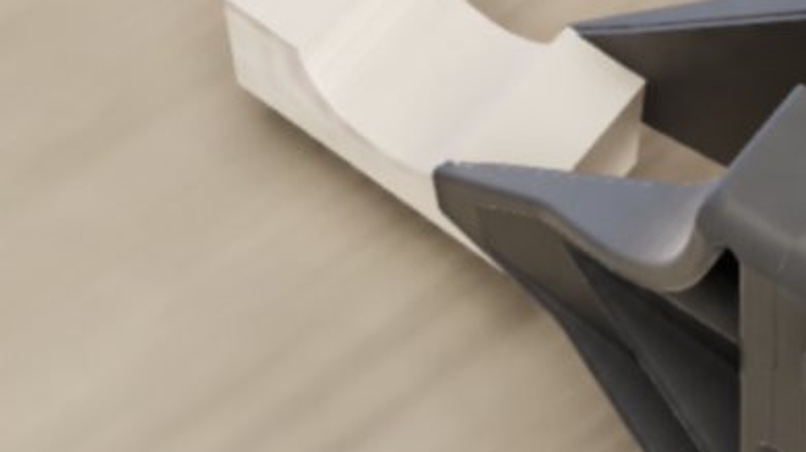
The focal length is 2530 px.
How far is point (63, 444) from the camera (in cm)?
40.3
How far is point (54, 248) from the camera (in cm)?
41.8
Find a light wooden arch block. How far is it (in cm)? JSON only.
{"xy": [399, 83], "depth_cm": 40.4}
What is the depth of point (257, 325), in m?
0.41
